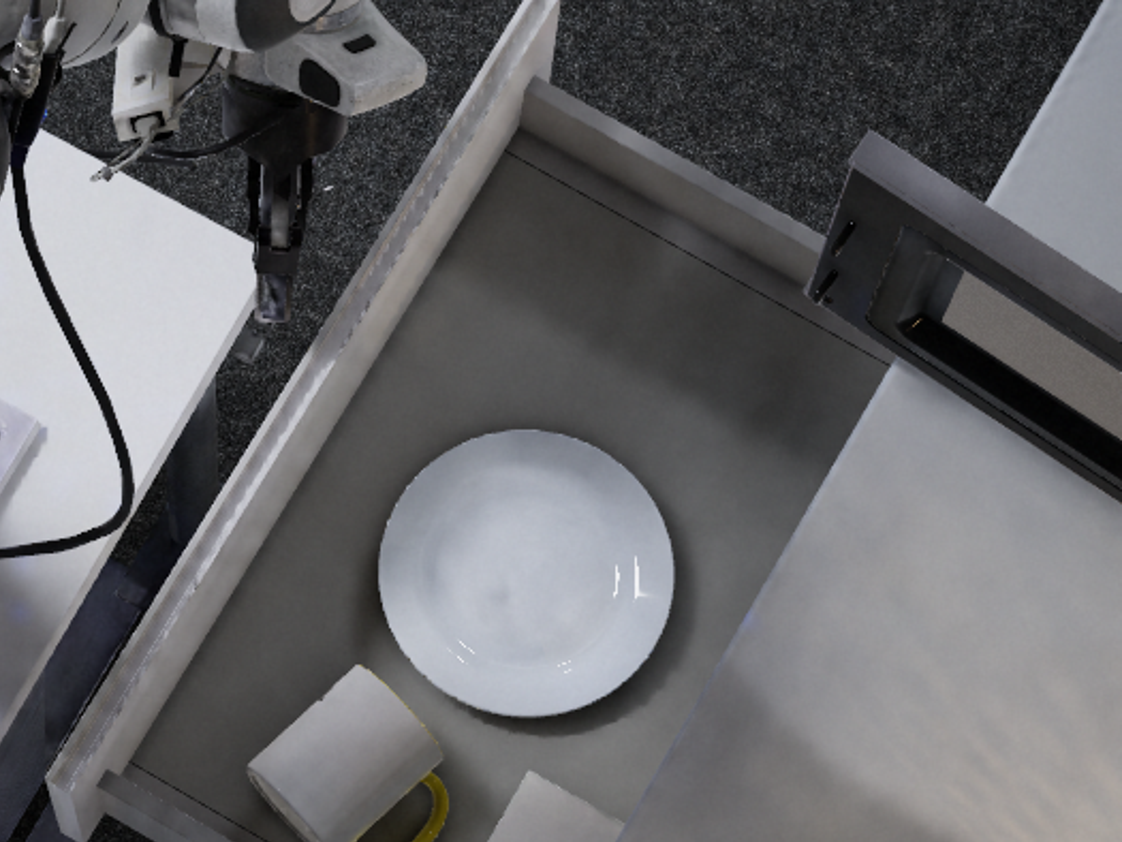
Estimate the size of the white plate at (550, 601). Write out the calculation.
Real span ≈ 18.9 cm
Edges: (423, 470), (630, 677)
Span in pixels = √((630 - 423)² + (677 - 470)²) = 293 px
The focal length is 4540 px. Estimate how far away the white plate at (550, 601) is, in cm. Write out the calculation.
Distance = focal length × real span / span in pixels = 4540 × 18.9 / 293 = 292.9 cm
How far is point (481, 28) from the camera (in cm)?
377.3
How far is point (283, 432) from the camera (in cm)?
280.2
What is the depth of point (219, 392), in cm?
368.0
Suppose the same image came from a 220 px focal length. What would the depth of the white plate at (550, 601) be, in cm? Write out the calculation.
Distance = focal length × real span / span in pixels = 220 × 18.9 / 293 = 14.2 cm
